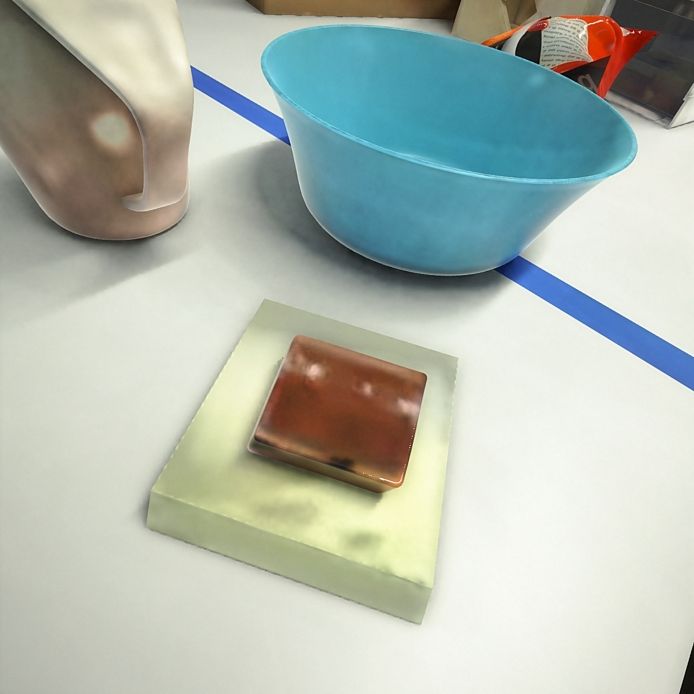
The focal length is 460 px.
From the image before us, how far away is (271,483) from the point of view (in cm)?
13.2

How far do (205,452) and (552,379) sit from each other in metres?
0.140

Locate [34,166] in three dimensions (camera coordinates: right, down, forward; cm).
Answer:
(-11.8, -6.8, 17.5)

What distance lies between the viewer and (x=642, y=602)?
136mm

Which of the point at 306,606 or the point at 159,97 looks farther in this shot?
the point at 159,97

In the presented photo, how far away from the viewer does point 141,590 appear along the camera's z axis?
0.389 ft

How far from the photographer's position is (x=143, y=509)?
0.434ft

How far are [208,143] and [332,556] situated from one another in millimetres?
256

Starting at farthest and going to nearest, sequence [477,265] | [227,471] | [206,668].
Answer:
[477,265] → [227,471] → [206,668]

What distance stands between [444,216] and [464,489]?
104 millimetres

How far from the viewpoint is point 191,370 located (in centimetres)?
16.8

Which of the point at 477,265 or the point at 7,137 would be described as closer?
the point at 7,137

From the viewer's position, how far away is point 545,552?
5.57 inches

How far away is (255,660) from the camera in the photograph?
112 mm

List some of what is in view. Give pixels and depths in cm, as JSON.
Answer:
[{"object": "blue bowl", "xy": [387, 127], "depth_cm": 29.5}]

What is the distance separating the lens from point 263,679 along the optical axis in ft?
0.361

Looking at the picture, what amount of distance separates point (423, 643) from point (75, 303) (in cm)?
16.9

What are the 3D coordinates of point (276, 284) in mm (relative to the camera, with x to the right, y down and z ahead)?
(-31, -28, 206)
